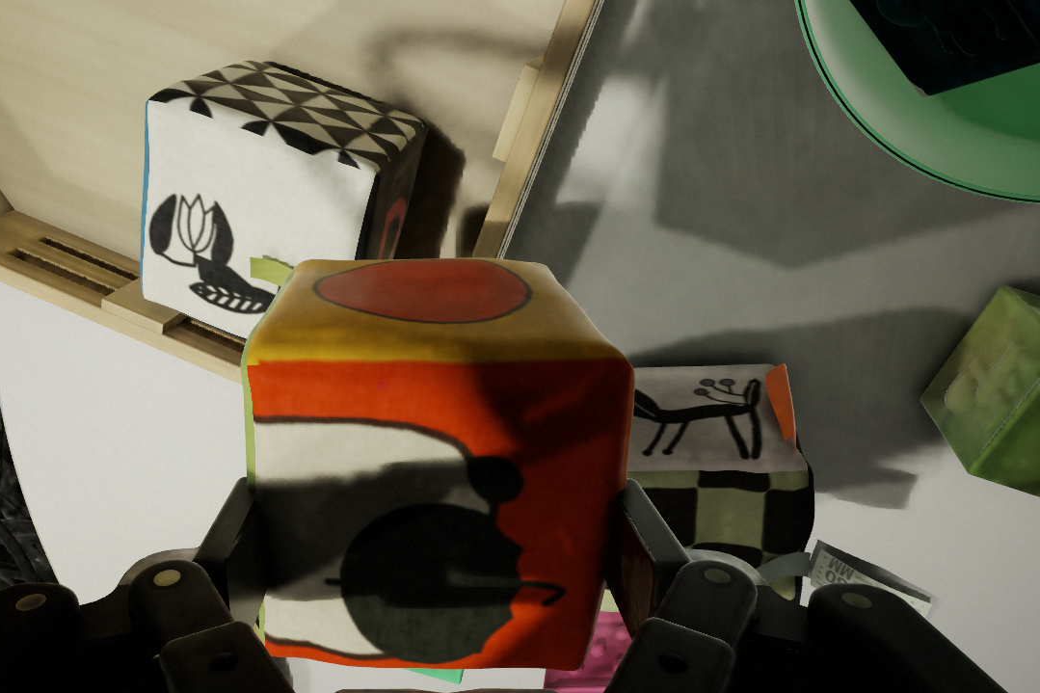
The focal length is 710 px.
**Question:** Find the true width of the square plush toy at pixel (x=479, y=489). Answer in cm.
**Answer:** 7.5

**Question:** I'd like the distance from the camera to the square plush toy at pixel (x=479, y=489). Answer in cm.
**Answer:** 14.1

